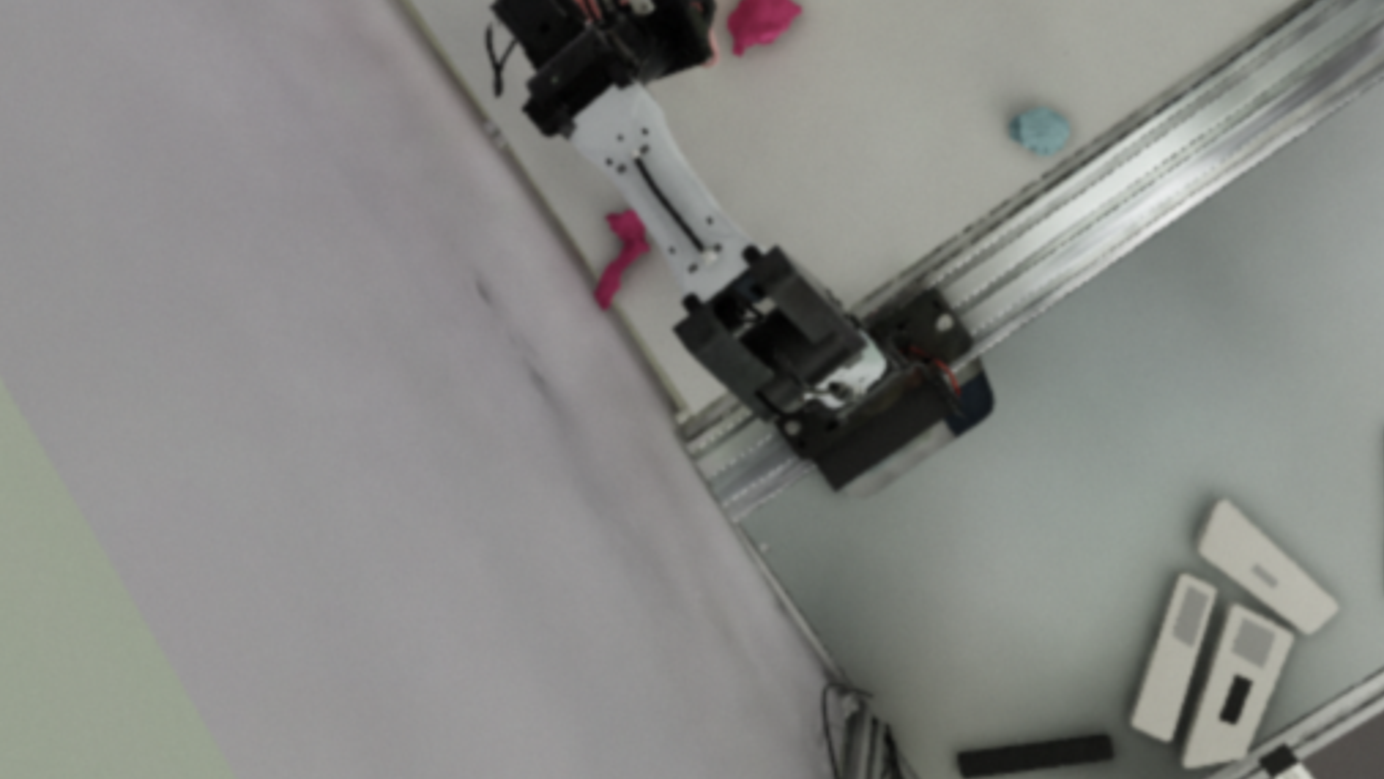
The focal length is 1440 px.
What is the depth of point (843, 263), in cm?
140.4
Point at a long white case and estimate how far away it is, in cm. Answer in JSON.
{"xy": [1158, 714], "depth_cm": 132.6}
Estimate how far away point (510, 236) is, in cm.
130.1
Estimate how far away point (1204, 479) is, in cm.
133.0
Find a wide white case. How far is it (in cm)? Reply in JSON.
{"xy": [1243, 671], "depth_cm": 131.1}
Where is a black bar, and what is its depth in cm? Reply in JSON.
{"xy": [988, 761], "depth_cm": 136.3}
